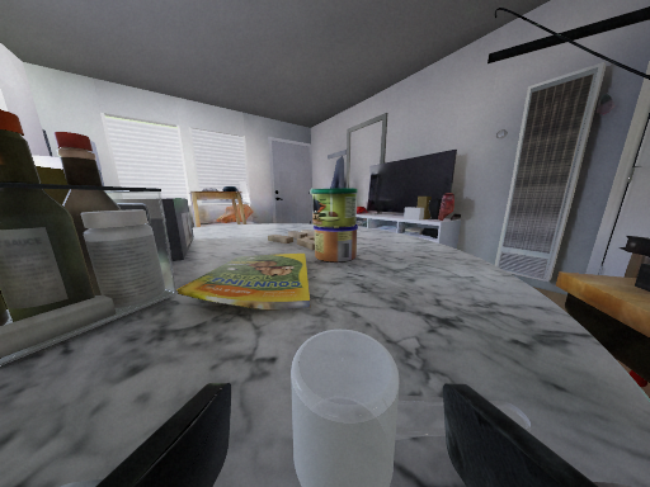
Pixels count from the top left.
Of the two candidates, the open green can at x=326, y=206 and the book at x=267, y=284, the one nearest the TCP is the book.
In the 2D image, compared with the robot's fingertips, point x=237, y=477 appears lower.
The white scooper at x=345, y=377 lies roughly 0.01 meters from the fingertips.
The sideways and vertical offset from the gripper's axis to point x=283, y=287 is 0.05 meters left and 0.03 meters up.
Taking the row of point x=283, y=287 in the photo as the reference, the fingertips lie below it.
